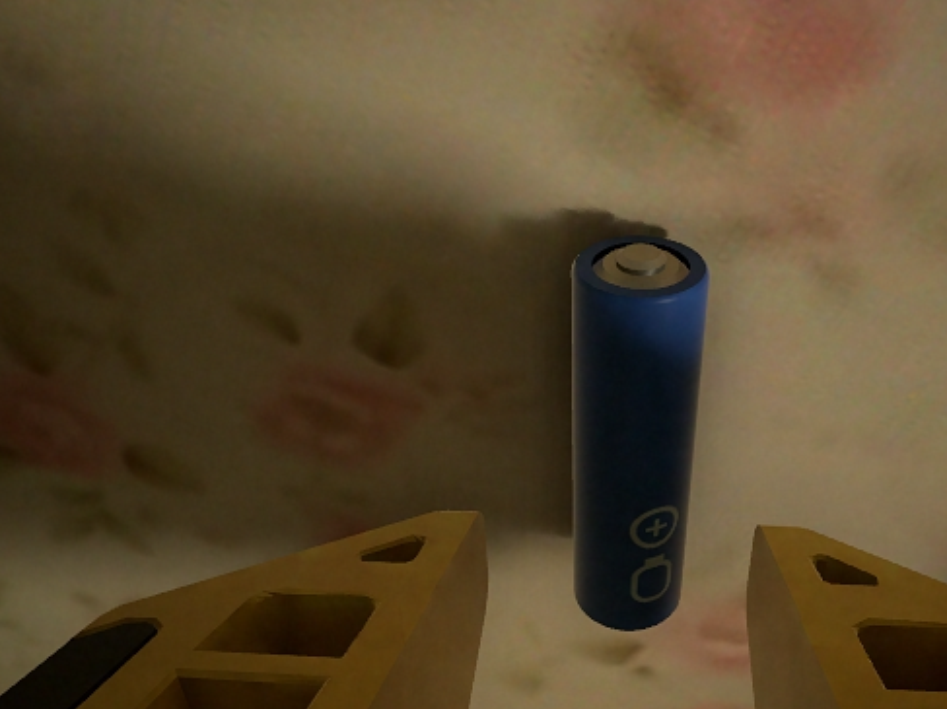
(1) I need to know whether pixel (253,327) is less than 2 centimeters from the hand's fingertips.
[a] Yes [b] No
Solution: b
(2) Left or right: where is pixel (825,286) relative to the jaws?
[a] left [b] right
Solution: b
(3) Lateral shift needed to align the end effector with pixel (391,311)?
[a] 3 centimeters right [b] 3 centimeters left
Solution: b
(4) if the hand moves 3.8 centimeters straight ahead, does it still fall short of pixel (391,311)
[a] Yes [b] No
Solution: b
